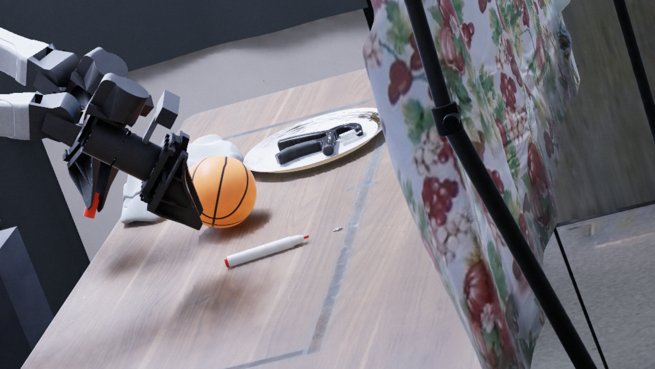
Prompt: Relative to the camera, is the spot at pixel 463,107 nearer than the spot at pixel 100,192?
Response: Yes.

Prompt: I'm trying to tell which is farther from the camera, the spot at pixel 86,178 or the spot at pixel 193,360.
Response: The spot at pixel 86,178.

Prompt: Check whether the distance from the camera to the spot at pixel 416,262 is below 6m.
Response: Yes.

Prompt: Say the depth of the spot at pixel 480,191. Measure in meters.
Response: 2.16m.

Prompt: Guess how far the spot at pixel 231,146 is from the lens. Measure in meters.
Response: 3.36m.

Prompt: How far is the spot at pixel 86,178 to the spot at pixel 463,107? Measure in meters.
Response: 0.79m.

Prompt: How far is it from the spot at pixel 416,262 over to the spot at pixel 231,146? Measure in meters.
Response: 0.75m.

